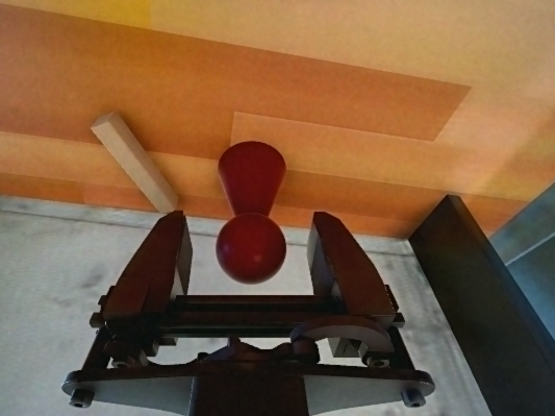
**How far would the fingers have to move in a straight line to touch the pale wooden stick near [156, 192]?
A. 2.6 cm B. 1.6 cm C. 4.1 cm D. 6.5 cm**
D. 6.5 cm

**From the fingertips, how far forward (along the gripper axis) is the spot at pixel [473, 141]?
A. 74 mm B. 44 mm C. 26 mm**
B. 44 mm

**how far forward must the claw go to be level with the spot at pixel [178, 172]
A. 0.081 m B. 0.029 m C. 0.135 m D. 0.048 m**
D. 0.048 m

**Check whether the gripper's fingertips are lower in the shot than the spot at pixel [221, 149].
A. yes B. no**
A. yes

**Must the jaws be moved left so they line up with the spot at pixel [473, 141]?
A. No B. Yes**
A. No

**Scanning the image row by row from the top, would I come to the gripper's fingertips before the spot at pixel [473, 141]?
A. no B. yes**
A. no

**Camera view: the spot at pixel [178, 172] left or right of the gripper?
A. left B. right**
A. left

